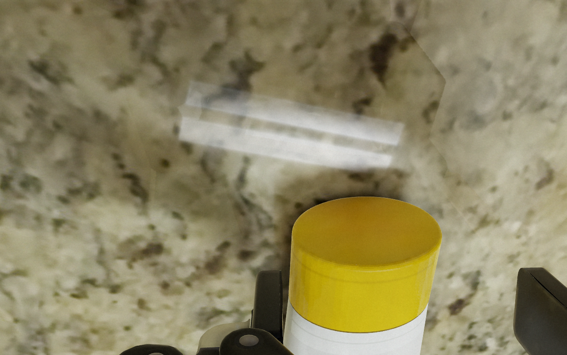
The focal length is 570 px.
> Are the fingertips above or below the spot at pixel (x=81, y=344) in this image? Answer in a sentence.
In the image, the fingertips are above the spot at pixel (x=81, y=344).
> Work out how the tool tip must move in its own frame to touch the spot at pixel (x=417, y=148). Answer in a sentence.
To bring the fingertips to the spot at pixel (x=417, y=148), the gripper must move 0.8 cm to the right, 4.0 cm up and 1.3 cm forward.
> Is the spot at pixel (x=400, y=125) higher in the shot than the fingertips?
Yes.
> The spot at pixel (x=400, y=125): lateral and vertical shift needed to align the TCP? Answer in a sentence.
Aiming the tool tip at the spot at pixel (x=400, y=125) without moving forward requires 0.2 cm to the right and 4.7 cm up.
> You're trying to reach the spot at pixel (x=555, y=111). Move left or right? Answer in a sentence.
In this image, the spot at pixel (x=555, y=111) sits on the gripper's right.
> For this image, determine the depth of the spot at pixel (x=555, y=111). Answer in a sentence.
In camera coordinates, the spot at pixel (x=555, y=111) has a depth of 17.4 cm.
